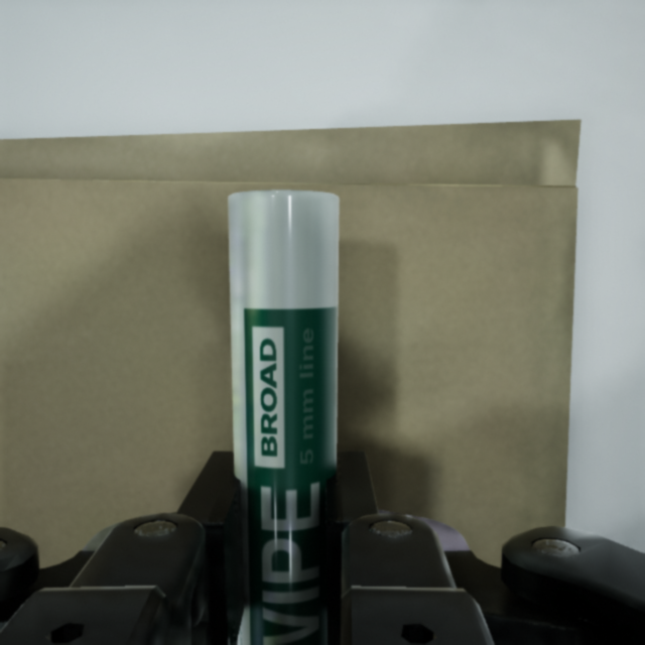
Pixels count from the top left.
The estimated depth of the brown paper @ x=465, y=151 from the camera is 6.1 inches.
Of the surface at x=101, y=163 and the surface at x=620, y=550, the lower depth value goes to the surface at x=620, y=550.
In camera coordinates, the surface at x=250, y=27 has a depth of 6.1 inches.
Seen from the camera, of the surface at x=397, y=188 and the surface at x=245, y=484 the further one is the surface at x=397, y=188.
The range from the camera to the surface at x=281, y=172 is 6.1 inches.
The straight-line distance between the brown paper @ x=465, y=151 and the surface at x=397, y=188 is 0.7 inches.
The surface at x=253, y=140 lies at roughly 6.1 inches from the camera.
